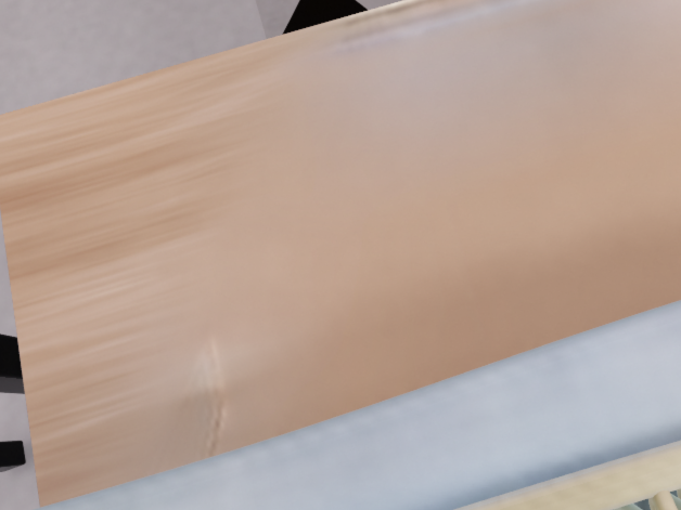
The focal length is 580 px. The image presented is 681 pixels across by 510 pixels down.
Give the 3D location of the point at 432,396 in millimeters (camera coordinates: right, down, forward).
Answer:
(20, 30, 122)

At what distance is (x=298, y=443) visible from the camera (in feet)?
0.409

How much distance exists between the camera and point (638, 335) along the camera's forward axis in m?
0.119

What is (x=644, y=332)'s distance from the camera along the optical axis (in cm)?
11.9

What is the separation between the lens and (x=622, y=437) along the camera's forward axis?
113 mm

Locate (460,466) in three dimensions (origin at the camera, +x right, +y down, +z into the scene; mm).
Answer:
(25, 43, 117)

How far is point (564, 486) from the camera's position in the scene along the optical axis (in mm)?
105

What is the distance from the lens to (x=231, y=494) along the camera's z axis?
12.4cm

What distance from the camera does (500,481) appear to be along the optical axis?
115mm

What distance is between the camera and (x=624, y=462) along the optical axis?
106mm

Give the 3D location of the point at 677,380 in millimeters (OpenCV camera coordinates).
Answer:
(71, 27, 115)

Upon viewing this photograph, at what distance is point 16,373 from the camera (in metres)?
0.511
